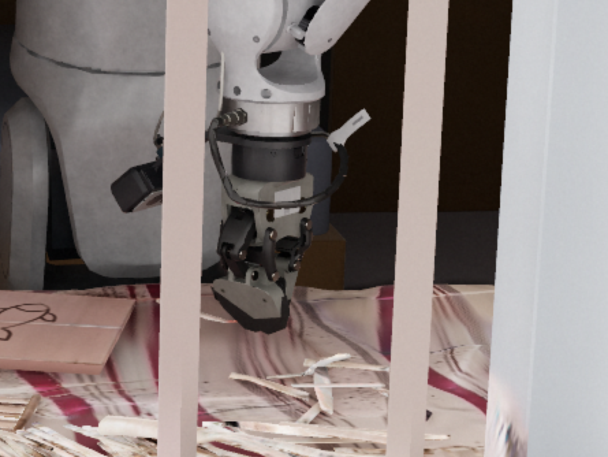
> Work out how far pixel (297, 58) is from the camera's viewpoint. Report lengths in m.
1.60 m
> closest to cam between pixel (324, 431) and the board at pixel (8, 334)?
pixel (324, 431)
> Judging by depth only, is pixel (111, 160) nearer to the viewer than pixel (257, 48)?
no
